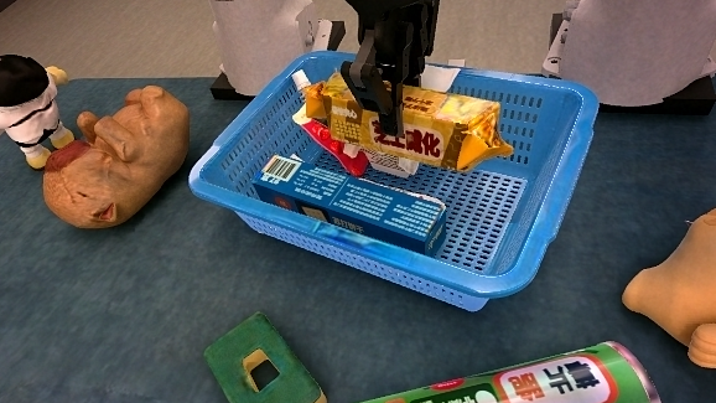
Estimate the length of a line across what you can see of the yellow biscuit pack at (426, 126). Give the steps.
True span ≈ 19.2 cm
Opposite edges: (306, 104), (505, 142)
Span in the image = √((505 − 306)² + (142 − 104)²) = 203 px
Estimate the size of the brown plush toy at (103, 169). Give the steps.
True span ≈ 20.3 cm
Opposite edges: (59, 217), (172, 95)
Span in the image = √((172 − 59)² + (217 − 95)²) = 166 px
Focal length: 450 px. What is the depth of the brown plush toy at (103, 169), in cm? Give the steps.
Distance = focal length × true span / span in the image = 450 × 20.3 / 166 = 55.0 cm
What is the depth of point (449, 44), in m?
2.06
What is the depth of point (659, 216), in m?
0.46
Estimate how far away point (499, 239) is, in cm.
47.0
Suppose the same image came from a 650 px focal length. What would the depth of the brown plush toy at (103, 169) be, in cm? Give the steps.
Distance = focal length × true span / span in the image = 650 × 20.3 / 166 = 79.5 cm
